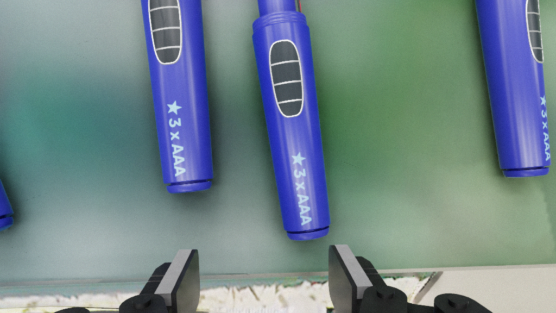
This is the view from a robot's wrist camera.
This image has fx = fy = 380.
Q: Depth of point 100,219 from the viewer? Measure in cm.
A: 26.0cm.
Q: Is point 117,58 less than 10cm out from the lens? (yes/no)
A: No.
Q: Which is farther away in this picture, point 71,72 or point 197,264?
A: Point 71,72.
Q: Based on this photo, what's the distance between point 100,219 and point 197,264? Measure in cm.
A: 14.2cm.
Q: What's the range from the camera to point 122,25? Measure in cm.
A: 27.2cm.
Q: Work out how far point 270,309 is from the camera's viewpoint. Measure in cm.
A: 25.9cm.
